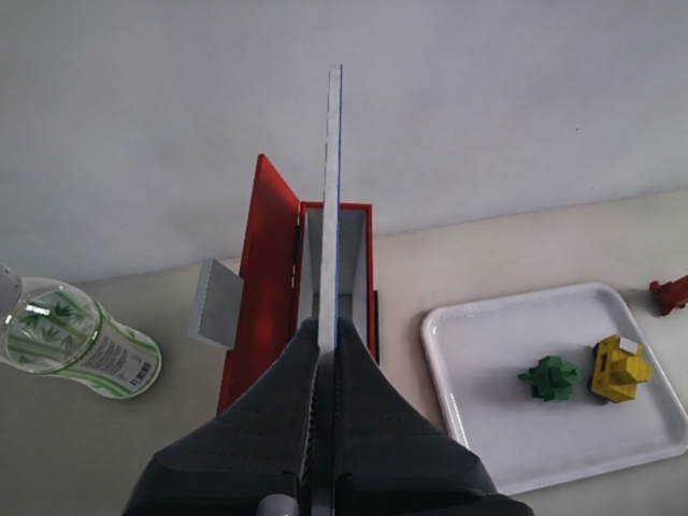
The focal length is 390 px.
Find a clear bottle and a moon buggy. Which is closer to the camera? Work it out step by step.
Clear bottle: at (48, 343), depth ≈ 26.7 cm
Moon buggy: at (619, 357), depth ≈ 41.2 cm
Compare the depths: 26.7 < 41.2
Closer: clear bottle
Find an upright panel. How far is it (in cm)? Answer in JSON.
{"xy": [318, 495], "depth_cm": 8.9}
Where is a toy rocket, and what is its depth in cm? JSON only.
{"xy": [679, 292], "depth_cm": 45.9}
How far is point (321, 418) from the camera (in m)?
0.093
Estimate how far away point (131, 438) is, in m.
0.396
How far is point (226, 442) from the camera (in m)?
0.061
